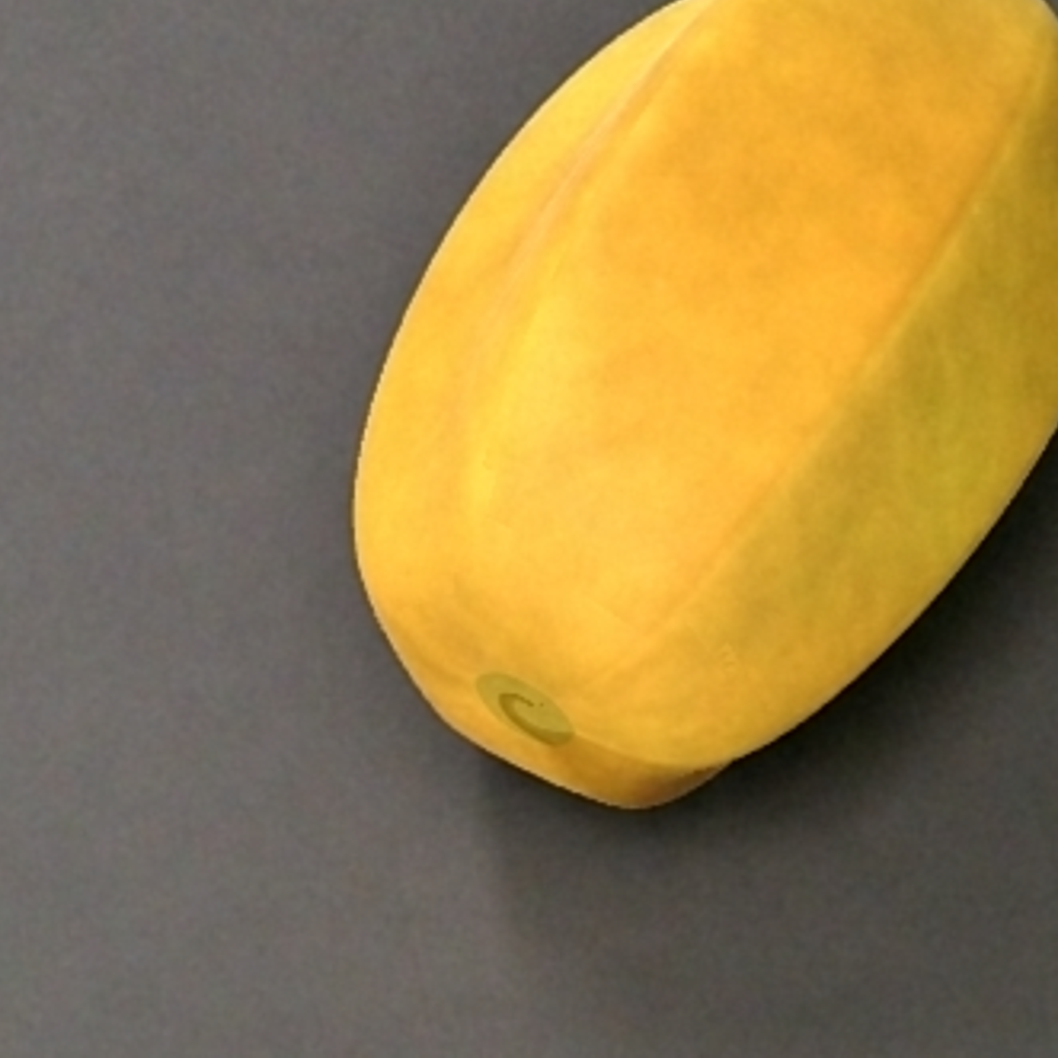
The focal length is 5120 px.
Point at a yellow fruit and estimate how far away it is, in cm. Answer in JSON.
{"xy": [612, 481], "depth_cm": 40.3}
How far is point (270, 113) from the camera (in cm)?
49.1
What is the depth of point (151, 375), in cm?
47.2
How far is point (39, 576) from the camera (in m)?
0.46
